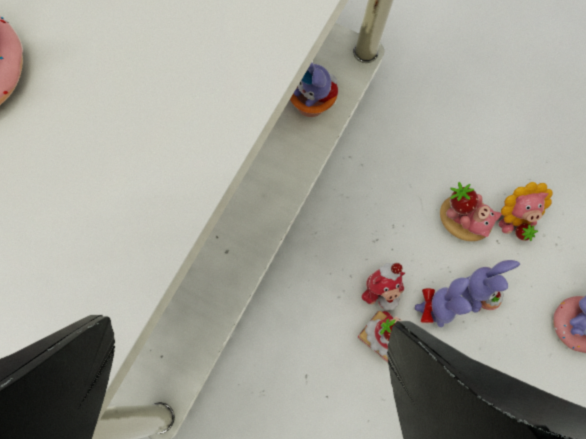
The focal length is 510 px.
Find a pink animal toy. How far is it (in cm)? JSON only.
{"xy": [516, 205], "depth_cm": 57.3}
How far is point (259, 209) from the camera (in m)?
0.546
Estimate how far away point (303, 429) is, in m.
0.551
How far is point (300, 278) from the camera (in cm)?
59.3
